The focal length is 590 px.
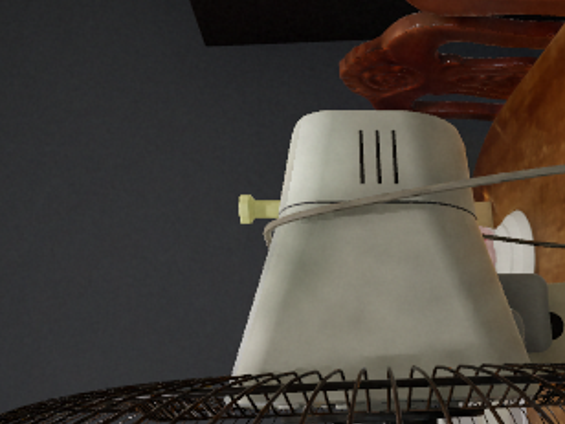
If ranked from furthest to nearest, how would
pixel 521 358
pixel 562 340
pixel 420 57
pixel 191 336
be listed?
1. pixel 191 336
2. pixel 420 57
3. pixel 562 340
4. pixel 521 358

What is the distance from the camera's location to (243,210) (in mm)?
315

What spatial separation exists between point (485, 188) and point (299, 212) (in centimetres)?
111.0

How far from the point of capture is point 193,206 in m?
2.033

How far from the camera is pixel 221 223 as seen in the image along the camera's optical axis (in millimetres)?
2014

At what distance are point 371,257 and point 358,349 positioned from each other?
0.043m

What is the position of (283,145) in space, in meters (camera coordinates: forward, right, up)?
(2.065, 0.009, 0.216)

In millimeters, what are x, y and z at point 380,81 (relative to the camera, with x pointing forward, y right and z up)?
(1126, 186, 239)

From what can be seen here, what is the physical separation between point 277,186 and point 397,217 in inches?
69.44

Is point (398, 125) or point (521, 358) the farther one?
point (398, 125)

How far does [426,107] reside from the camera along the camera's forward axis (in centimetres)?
126.8

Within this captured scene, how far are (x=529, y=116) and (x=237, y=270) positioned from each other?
1.179 meters

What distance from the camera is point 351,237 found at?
0.882 ft

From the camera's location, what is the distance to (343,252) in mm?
266

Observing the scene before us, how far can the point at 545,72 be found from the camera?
931mm

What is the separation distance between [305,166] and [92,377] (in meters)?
1.824

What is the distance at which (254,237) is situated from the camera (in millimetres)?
1995

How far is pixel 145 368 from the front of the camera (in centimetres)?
191.4

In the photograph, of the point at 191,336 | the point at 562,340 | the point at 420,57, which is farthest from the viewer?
the point at 191,336

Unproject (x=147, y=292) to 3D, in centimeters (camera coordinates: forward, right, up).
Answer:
(197.3, -42.9, -26.8)

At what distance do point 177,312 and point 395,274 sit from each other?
1760mm

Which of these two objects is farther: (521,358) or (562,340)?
(562,340)
